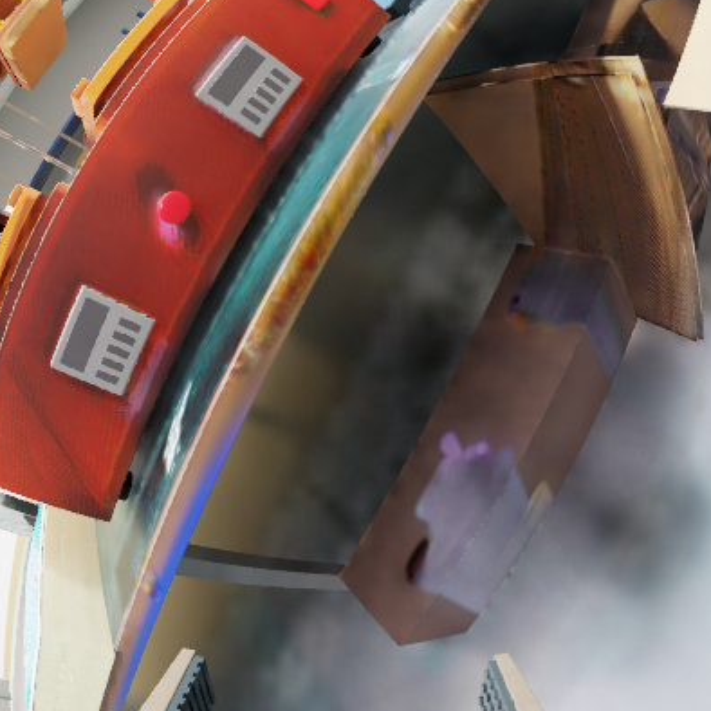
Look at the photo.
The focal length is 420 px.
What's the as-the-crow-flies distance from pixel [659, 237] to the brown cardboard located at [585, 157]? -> 15.8 cm
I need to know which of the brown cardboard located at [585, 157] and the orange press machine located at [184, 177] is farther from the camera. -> the brown cardboard
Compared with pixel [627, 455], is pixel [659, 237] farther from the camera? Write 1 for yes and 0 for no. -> 0
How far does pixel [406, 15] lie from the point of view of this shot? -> 26.5 cm
